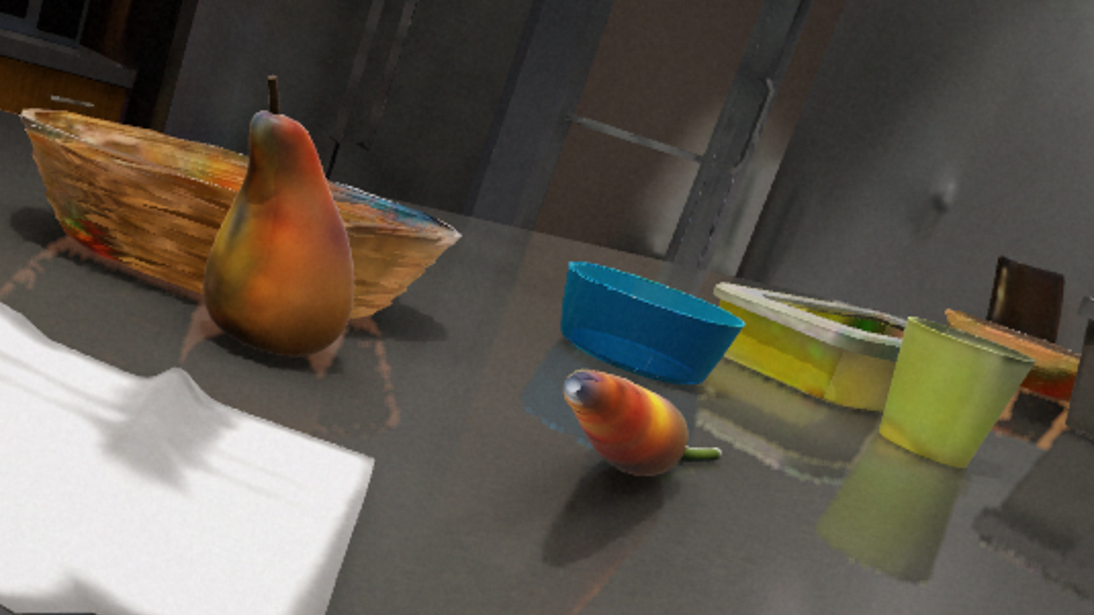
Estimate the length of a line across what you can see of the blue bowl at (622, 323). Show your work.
Real size ≈ 10.5 cm
Edges: (562, 300), (723, 353)
Apparent size = √((723 - 562)² + (353 - 300)²) = 169 px
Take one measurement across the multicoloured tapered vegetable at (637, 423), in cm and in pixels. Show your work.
Real size ≈ 3.3 cm
Edges: (604, 459), (662, 398)
Apparent size = √((662 - 604)² + (459 - 398)²) = 84 px
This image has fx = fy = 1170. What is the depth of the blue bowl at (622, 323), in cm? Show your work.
Depth = focal length × real size / apparent size = 1170 × 10.5 / 169 = 72.7 cm
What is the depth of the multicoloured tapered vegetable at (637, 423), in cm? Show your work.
Depth = focal length × real size / apparent size = 1170 × 3.3 / 84 = 46.0 cm
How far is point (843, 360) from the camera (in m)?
0.832
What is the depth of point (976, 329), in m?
1.406
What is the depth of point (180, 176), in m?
0.529
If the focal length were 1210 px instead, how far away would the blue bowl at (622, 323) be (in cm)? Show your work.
Depth = focal length × real size / apparent size = 1210 × 10.5 / 169 = 75.2 cm
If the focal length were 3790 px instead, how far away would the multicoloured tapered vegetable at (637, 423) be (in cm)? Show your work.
Depth = focal length × real size / apparent size = 3790 × 3.3 / 84 = 148.9 cm
